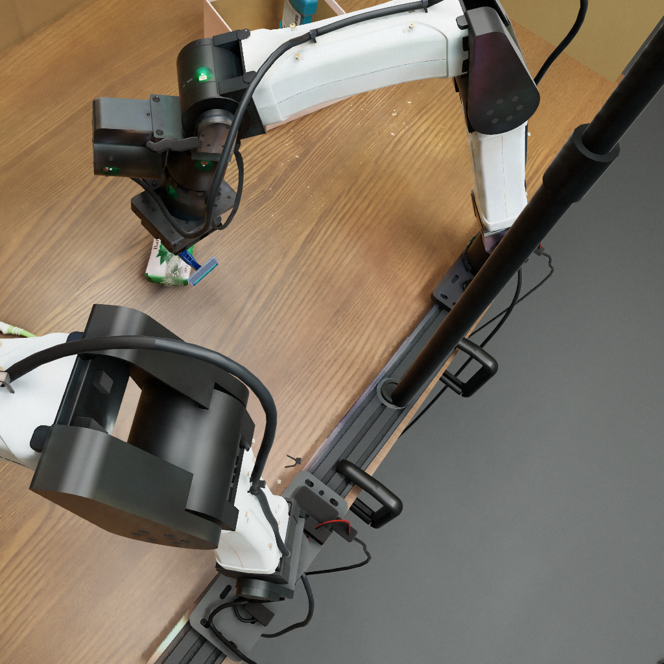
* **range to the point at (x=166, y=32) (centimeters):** 104.5
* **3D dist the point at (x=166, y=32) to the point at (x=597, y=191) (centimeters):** 156.2
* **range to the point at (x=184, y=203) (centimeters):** 64.6
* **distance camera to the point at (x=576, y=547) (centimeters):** 156.3
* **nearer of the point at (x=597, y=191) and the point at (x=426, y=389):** point at (x=426, y=389)
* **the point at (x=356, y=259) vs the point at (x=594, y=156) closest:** point at (x=594, y=156)
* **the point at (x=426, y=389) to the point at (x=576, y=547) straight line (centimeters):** 96.8
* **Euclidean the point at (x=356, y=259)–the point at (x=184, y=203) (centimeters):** 32.8
